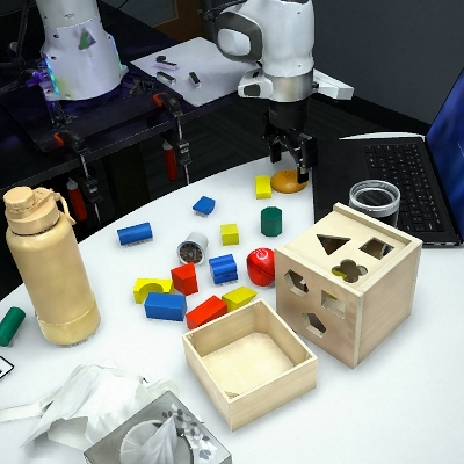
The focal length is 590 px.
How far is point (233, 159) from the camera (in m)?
2.577
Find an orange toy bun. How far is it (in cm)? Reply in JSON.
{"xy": [285, 180], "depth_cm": 114.3}
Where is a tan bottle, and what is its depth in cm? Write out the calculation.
Position in the image: (58, 248)
Endpoints: (26, 289), (85, 270)
Size in the image = sqrt((85 - 26)^2 + (289 - 270)^2) = 62 px
Actual size ≈ 8.8 cm
Distance from the camera = focal length * actual size / size in the image = 590 * 8.8 / 62 = 83.7 cm
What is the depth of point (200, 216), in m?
1.118
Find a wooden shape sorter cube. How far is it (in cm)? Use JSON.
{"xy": [336, 335], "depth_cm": 79.0}
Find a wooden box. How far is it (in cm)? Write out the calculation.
Position in the image: (245, 381)
Endpoints: (201, 386), (296, 336)
Size in the image = sqrt((296 - 201)^2 + (386 - 336)^2) = 107 px
Actual size ≈ 14.5 cm
Distance from the camera = focal length * actual size / size in the image = 590 * 14.5 / 107 = 80.0 cm
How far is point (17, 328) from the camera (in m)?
0.929
